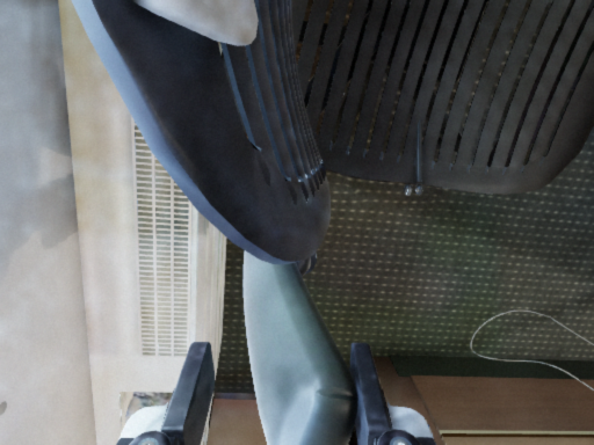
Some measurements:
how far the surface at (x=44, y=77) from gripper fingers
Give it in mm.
303 millimetres
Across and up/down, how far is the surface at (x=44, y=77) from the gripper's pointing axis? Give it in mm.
197 millimetres to the left and 90 millimetres up
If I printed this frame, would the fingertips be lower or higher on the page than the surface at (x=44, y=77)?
lower
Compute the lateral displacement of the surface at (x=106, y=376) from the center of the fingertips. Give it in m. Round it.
0.21 metres to the left
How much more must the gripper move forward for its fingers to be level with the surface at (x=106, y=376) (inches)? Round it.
8 inches
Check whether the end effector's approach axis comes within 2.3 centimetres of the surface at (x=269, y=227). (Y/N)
N
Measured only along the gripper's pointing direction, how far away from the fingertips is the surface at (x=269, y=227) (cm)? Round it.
1 centimetre
